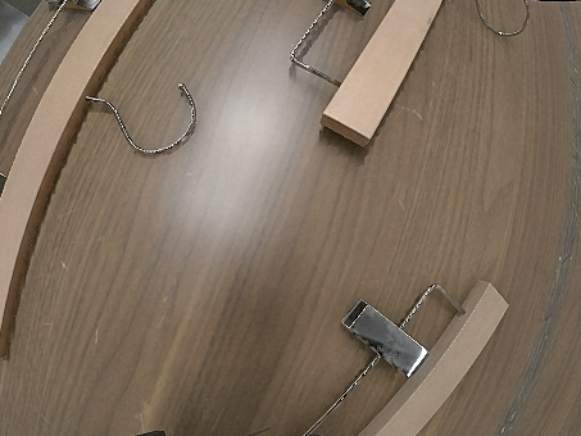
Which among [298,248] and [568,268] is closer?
[298,248]

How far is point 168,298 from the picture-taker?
16.5 centimetres

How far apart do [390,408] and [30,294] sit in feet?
0.756

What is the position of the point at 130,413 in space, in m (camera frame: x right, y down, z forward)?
(-0.093, 0.118, 0.156)

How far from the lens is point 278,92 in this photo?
0.182m

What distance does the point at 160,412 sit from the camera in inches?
6.24

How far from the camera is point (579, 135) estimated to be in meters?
0.216

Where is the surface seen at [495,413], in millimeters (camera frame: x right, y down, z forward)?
(158, 143, 184)

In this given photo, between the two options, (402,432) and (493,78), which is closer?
(402,432)

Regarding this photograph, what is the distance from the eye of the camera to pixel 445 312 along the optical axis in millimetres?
184

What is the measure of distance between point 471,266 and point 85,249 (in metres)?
0.235

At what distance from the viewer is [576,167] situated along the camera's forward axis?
8.31 inches

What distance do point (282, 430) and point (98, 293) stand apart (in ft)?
0.440

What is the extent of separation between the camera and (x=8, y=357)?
0.481ft

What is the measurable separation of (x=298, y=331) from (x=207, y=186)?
9.3 cm

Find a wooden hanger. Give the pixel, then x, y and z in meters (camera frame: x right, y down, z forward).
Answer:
[450, 363], at (0.097, 0.085, 0.168)

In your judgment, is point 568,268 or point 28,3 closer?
point 568,268

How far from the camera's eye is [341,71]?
0.188 m
